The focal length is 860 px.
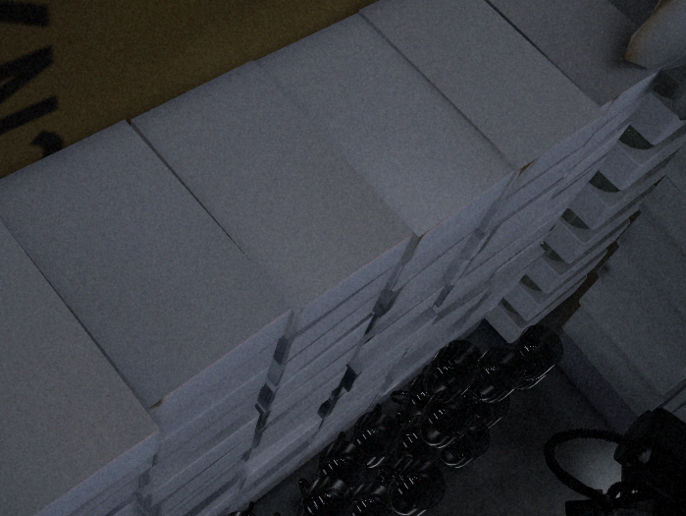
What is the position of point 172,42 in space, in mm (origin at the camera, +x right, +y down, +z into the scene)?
(-103, -130, 522)

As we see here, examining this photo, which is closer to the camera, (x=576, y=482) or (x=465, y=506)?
(x=576, y=482)

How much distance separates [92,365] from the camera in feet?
1.52

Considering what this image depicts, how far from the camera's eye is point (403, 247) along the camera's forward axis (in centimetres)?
56.4

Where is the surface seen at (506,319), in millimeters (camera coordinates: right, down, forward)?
(208, 79, 1092)

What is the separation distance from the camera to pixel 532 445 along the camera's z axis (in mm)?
1050

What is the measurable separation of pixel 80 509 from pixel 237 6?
1.027 feet

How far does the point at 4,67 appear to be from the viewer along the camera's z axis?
17.41 inches

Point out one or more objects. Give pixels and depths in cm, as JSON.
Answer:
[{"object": "dark glass mug", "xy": [319, 513], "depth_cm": 92.2}]

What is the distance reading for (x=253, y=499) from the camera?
932 mm

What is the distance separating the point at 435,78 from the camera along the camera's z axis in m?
0.63

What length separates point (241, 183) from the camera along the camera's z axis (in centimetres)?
54.8

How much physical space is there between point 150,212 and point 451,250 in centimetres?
24.9

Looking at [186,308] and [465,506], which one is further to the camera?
[465,506]

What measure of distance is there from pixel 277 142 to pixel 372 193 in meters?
0.07

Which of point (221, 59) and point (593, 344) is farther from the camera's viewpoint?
point (593, 344)

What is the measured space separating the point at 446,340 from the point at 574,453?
0.24 meters

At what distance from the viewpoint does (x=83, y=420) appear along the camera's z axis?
0.45 meters
